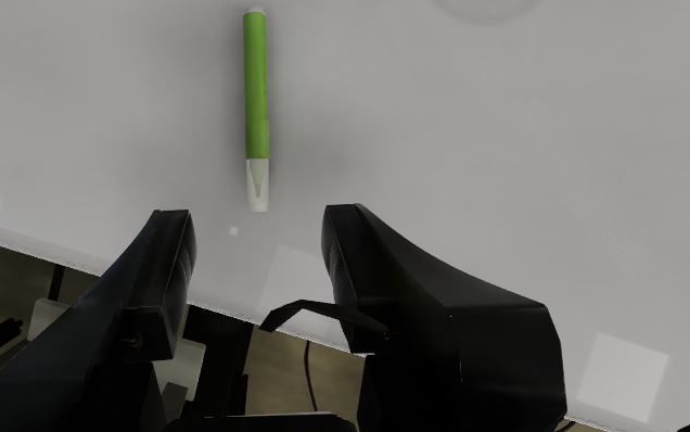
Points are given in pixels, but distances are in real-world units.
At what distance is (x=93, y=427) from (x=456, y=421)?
6.2cm

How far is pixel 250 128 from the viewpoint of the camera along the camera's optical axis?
0.193 metres

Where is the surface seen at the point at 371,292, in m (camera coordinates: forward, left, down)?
(0.092, -0.003, 0.017)

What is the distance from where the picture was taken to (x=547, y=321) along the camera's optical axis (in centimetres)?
7.2

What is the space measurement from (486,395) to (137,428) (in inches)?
2.32

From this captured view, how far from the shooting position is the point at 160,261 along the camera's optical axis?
8.7cm

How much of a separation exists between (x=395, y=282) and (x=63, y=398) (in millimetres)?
73

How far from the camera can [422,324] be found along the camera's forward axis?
0.079 m

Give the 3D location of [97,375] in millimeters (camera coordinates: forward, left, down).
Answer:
(60, 49, 31)

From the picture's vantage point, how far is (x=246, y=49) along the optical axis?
187 millimetres

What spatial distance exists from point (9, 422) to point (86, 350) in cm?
1.5

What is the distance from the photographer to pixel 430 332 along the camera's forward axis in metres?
0.076

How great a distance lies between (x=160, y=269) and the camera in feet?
0.278

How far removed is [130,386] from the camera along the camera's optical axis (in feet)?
0.196
